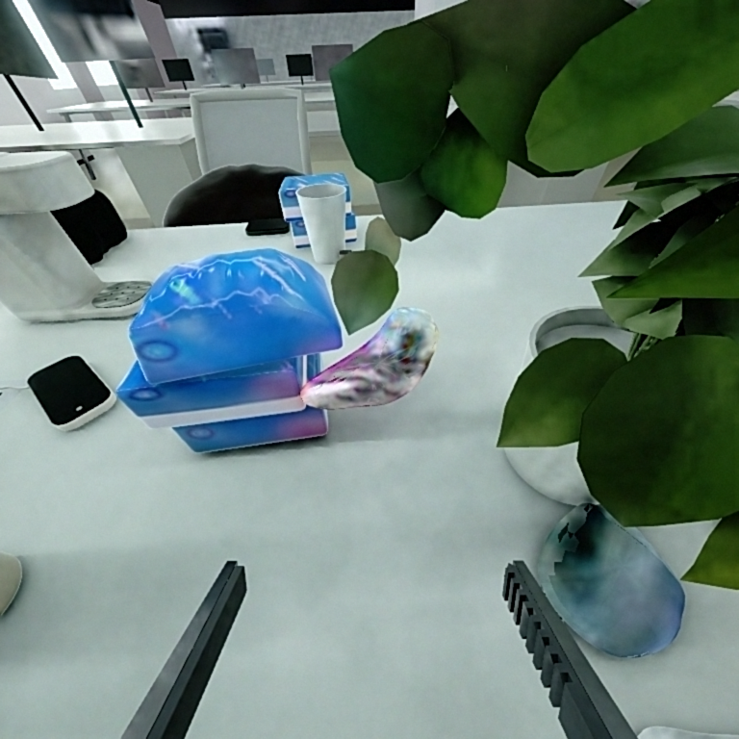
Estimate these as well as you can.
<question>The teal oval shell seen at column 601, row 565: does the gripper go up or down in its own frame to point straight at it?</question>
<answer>down</answer>
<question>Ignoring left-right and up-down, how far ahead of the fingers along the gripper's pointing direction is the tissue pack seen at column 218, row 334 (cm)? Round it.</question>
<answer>11 cm</answer>
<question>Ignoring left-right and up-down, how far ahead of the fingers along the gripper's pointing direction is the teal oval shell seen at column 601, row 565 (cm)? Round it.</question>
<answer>8 cm</answer>
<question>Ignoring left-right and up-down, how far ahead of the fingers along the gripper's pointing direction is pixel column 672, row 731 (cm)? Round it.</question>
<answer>2 cm</answer>
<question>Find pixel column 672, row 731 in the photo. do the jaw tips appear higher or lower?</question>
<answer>higher</answer>
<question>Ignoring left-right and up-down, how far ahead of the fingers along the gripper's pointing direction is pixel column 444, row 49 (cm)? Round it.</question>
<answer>7 cm</answer>
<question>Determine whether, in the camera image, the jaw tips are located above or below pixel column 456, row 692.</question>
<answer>above</answer>
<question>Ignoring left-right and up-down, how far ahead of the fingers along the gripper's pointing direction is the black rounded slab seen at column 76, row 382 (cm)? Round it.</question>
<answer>26 cm</answer>
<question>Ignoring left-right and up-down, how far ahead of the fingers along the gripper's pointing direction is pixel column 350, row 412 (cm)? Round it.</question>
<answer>23 cm</answer>
